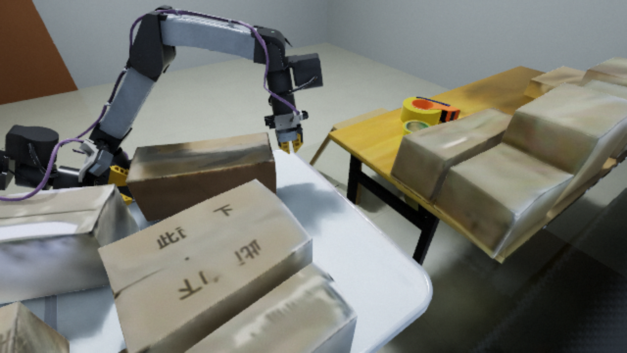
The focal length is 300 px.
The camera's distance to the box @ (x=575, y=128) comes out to 60 centimeters.
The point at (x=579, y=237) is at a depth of 156 centimeters.
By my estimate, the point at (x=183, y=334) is 35 centimeters from the camera.
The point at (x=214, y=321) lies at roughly 38 centimeters from the camera.
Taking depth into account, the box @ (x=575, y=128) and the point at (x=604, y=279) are 125 centimeters apart.
